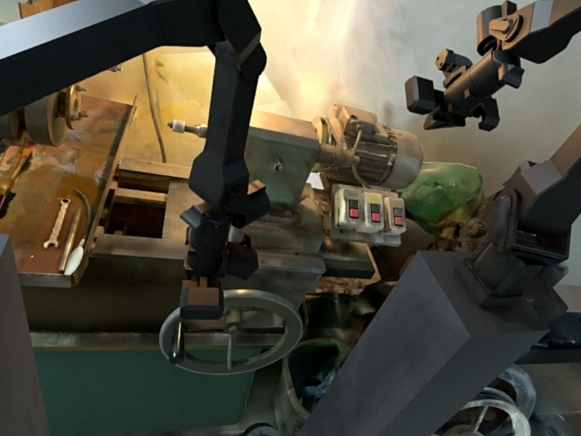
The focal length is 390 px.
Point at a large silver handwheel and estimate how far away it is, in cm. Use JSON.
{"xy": [173, 339], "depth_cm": 67.8}
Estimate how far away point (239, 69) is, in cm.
41.2
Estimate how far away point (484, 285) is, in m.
0.494
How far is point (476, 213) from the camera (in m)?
1.233
